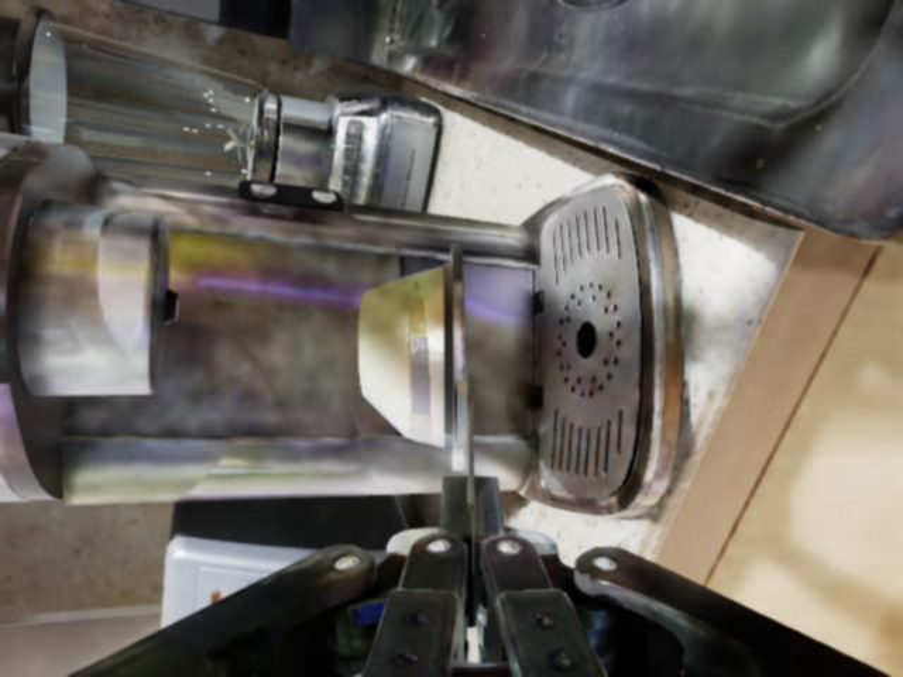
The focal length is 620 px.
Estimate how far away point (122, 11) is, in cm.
64.1
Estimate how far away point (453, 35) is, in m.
0.44
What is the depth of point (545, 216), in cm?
36.0
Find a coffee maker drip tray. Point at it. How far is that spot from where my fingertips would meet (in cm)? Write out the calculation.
Where the fingertips would meet: at (468, 510), depth ≈ 17.3 cm
Coffee maker drip tray: at (604, 251), depth ≈ 29.7 cm
Forward = object depth - fingertip depth = 29.7 - 17.3 = 12.4 cm
Right of the fingertips ≈ 6.8 cm
Down from the fingertips ≈ -8.9 cm
Distance = √(forward² + right² + down²) = √(12.4² + 6.8² + (-8.9)²) = 16.7 cm
